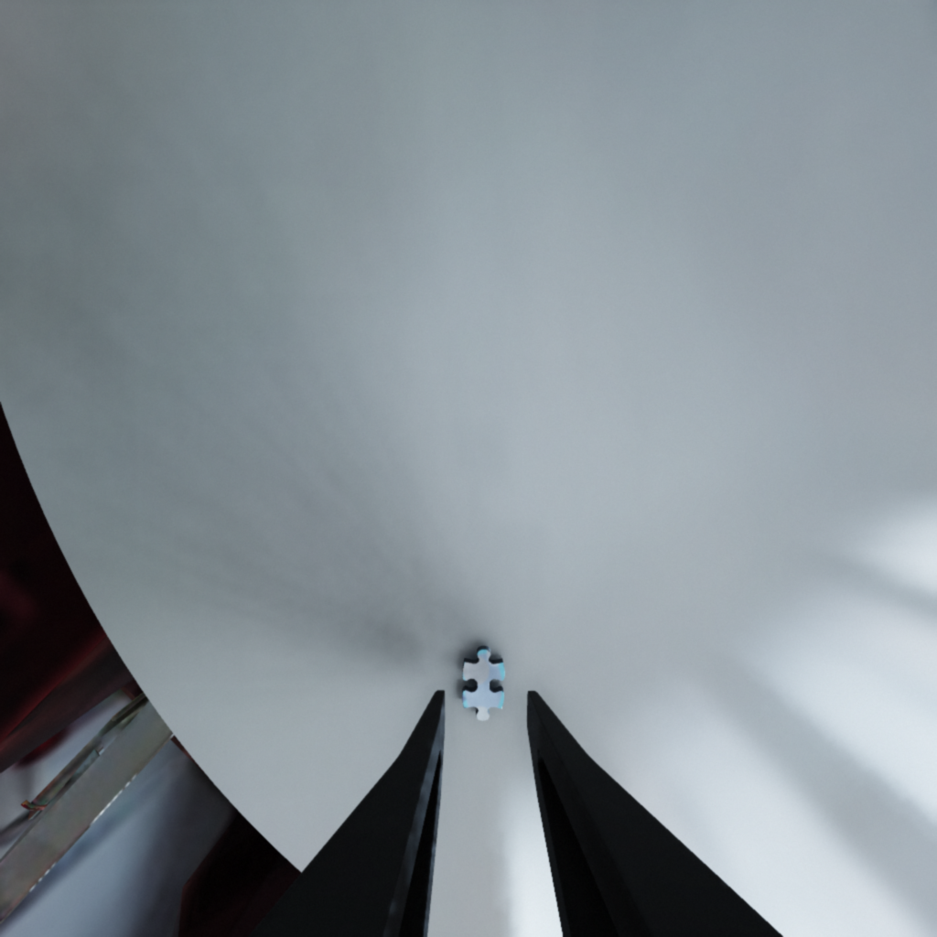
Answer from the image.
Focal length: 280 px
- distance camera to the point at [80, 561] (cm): 11
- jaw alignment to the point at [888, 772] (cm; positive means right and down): [16, 4]
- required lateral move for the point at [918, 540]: right
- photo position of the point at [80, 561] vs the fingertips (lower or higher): higher
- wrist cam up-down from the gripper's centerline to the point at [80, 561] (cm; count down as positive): -5
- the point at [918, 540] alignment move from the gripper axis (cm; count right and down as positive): [16, -6]
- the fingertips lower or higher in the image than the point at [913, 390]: lower
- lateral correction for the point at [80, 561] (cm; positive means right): -15
